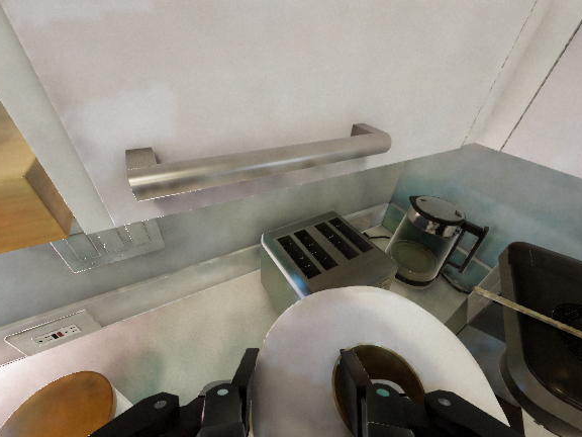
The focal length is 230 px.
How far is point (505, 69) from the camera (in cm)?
25.6
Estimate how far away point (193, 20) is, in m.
0.107
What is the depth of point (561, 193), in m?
0.518
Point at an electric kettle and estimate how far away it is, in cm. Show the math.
Pixel: (423, 228)
Opposite edges: (413, 286), (454, 204)
Span in the image = sqrt((454 - 413)^2 + (286 - 204)^2) = 92 px
Actual span ≈ 26.4 cm
Depth = focal length * actual span / span in the image = 230 * 26.4 / 92 = 66.0 cm
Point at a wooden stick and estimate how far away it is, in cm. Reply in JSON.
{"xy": [562, 327], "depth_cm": 26.9}
